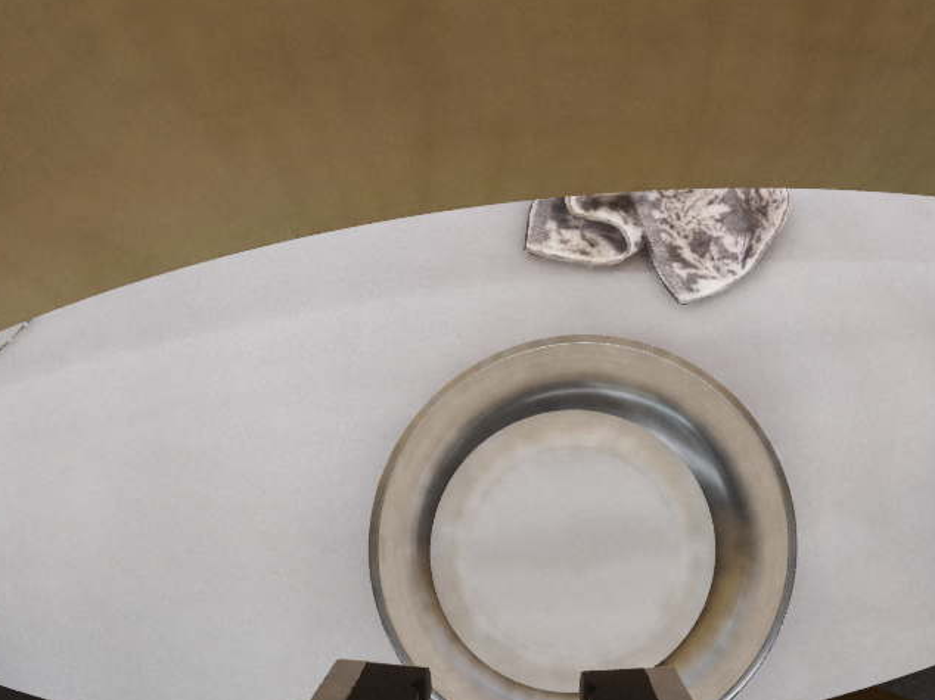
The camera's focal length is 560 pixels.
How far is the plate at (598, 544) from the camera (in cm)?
43.9
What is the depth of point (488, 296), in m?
0.487
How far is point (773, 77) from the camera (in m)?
0.092
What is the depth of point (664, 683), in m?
0.073
